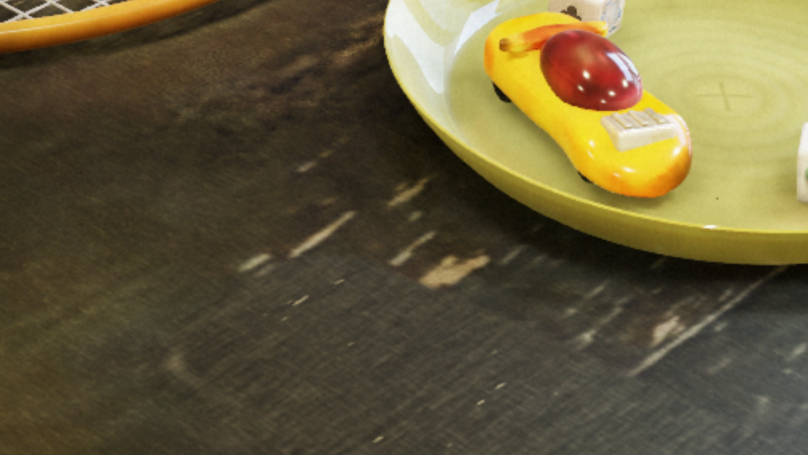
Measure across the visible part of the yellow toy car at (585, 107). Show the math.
True size: about 2.9 cm
Edge pixels: (555, 139), (631, 61)
Apparent size = sqrt((631 - 555)^2 + (139 - 61)^2) = 109 px
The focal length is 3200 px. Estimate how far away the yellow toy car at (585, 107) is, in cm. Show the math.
Distance from the camera = focal length * true size / apparent size = 3200 * 2.9 / 109 = 85.1 cm
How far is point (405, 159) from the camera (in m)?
0.832
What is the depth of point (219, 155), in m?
0.828
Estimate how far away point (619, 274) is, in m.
0.793
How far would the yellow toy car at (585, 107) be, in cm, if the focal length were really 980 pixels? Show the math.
Distance from the camera = focal length * true size / apparent size = 980 * 2.9 / 109 = 26.1 cm
